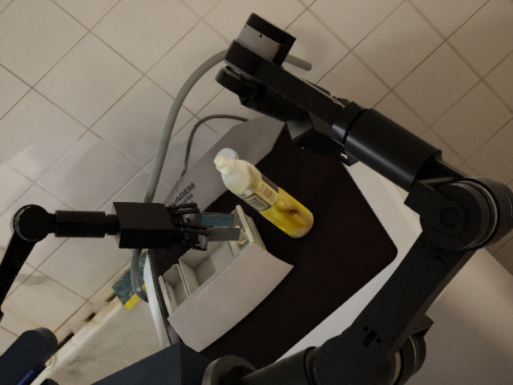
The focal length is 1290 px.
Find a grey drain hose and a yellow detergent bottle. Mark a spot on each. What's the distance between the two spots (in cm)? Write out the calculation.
Grey drain hose: pixel (166, 143), depth ≈ 245.9 cm
Yellow detergent bottle: pixel (293, 222), depth ≈ 224.1 cm
Gap across the image ≈ 27.7 cm
Depth gap = 245.9 − 224.1 = 21.8 cm
Distance = √(gap across the image² + depth gap²) = √(27.7² + 21.8²) = 35.2 cm
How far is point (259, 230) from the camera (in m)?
2.356
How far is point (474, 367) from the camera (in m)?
2.303
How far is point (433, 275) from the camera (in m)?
1.516
